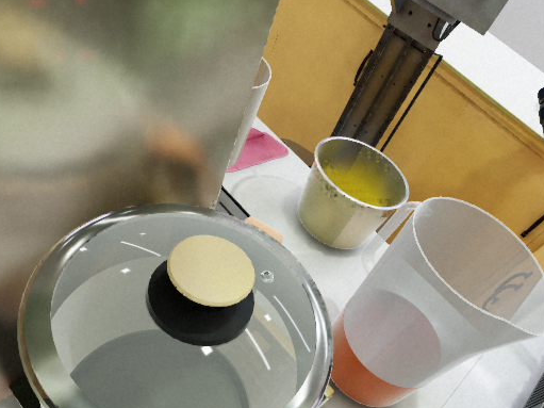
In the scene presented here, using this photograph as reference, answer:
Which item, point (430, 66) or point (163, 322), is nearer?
point (163, 322)

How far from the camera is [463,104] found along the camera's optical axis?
1.384m

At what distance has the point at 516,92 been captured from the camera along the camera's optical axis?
1431 mm

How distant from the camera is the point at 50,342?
0.177 m

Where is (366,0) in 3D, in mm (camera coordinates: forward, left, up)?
(1522, -317, 634)

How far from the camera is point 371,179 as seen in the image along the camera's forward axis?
64.8 centimetres

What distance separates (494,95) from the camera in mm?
1326

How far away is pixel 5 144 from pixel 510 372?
61.5 centimetres

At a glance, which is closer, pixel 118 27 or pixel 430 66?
pixel 118 27

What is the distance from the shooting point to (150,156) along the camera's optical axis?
0.262 m

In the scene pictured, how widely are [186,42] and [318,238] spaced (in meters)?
0.400

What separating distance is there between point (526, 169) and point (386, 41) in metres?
0.573

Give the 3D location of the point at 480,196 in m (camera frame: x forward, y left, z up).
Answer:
(1.403, -0.698, 0.012)

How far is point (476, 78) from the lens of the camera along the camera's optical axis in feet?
4.507

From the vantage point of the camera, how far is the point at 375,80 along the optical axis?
1.280 meters

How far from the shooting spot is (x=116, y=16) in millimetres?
196

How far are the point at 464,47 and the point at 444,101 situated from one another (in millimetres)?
268

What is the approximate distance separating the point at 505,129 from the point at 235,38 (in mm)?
1293

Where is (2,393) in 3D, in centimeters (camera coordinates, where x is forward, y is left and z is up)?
(31.9, 21.0, -15.0)

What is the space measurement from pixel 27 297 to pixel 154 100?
11.6 centimetres
